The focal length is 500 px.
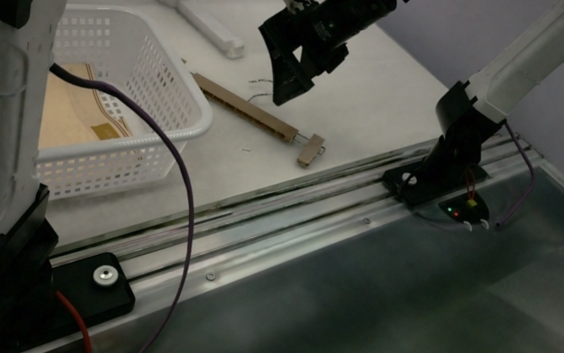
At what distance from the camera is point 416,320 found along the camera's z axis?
1.941 feet

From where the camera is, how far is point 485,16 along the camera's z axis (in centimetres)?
100.4

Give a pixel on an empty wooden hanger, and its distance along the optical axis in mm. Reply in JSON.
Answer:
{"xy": [309, 155], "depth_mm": 727}

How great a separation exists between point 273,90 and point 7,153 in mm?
434

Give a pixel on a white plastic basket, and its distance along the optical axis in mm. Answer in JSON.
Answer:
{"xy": [123, 45], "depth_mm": 707}

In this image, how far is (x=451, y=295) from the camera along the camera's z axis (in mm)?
635

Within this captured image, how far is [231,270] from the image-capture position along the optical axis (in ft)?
1.86

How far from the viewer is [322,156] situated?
2.498ft

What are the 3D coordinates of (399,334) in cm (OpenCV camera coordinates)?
(13.6, 18.1, 57.1)

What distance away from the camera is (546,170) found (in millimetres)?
923

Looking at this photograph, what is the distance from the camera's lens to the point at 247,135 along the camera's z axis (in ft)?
2.44

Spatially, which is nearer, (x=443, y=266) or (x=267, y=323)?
(x=267, y=323)

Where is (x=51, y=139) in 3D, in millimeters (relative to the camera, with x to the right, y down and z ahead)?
(-278, -44, 614)

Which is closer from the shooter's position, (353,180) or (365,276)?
(365,276)

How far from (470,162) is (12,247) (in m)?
0.61

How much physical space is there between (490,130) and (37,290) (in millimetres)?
586

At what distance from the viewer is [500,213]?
787 mm

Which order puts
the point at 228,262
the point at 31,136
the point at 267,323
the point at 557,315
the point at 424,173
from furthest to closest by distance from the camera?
1. the point at 424,173
2. the point at 557,315
3. the point at 228,262
4. the point at 267,323
5. the point at 31,136

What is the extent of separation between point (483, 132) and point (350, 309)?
0.32m
